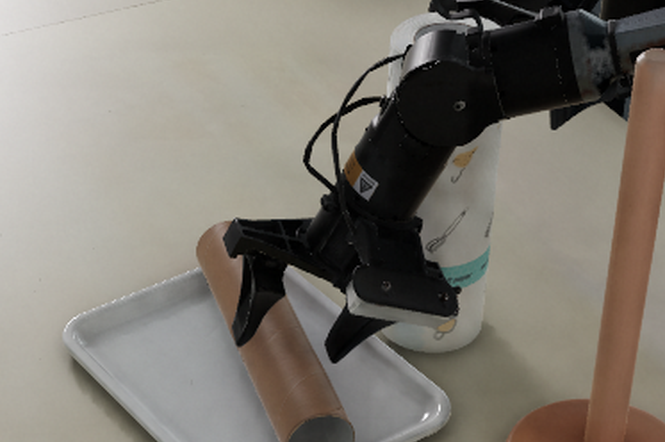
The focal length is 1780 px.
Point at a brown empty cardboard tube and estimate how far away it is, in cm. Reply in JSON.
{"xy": [280, 360], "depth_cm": 124.6}
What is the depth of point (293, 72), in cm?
169.1
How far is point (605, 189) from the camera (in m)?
1.526
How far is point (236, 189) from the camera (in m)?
1.526
